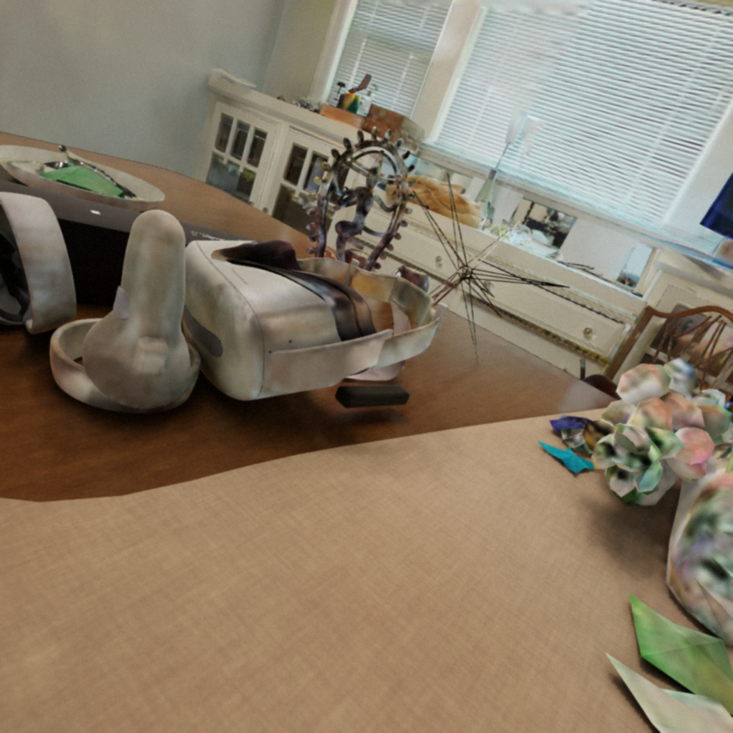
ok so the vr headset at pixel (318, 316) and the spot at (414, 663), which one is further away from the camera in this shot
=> vr headset at pixel (318, 316)
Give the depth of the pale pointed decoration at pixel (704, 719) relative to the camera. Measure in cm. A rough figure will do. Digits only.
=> 24
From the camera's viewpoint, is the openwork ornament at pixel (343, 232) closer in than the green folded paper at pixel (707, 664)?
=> no
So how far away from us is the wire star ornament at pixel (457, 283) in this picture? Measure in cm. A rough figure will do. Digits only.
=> 68
